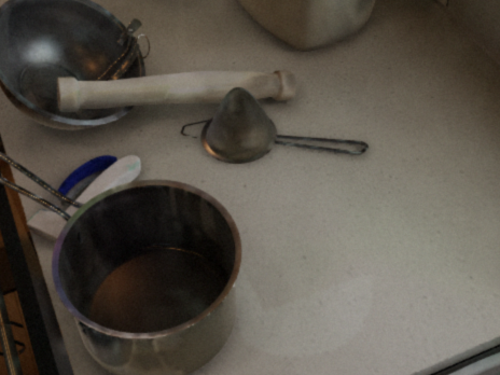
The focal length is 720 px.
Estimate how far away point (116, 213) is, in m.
0.721
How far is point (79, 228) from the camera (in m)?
0.691
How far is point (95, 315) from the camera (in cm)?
72.5
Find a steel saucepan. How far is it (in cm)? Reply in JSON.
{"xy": [143, 301], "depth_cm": 73.1}
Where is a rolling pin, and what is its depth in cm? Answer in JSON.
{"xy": [157, 88], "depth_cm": 85.9}
